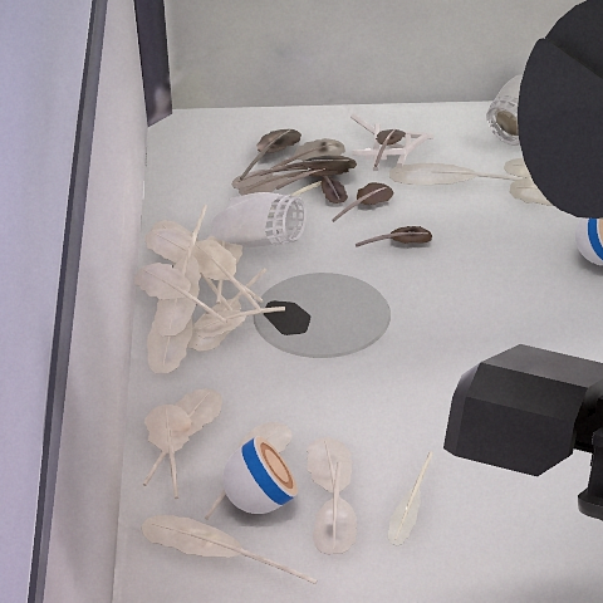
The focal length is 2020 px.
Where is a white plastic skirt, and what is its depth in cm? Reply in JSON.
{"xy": [246, 229], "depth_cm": 87.9}
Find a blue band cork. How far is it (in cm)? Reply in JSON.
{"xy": [266, 489], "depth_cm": 73.9}
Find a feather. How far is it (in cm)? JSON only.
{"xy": [406, 515], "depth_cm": 75.2}
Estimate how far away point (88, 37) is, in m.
0.756
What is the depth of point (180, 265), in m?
0.855
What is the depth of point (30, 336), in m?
0.547
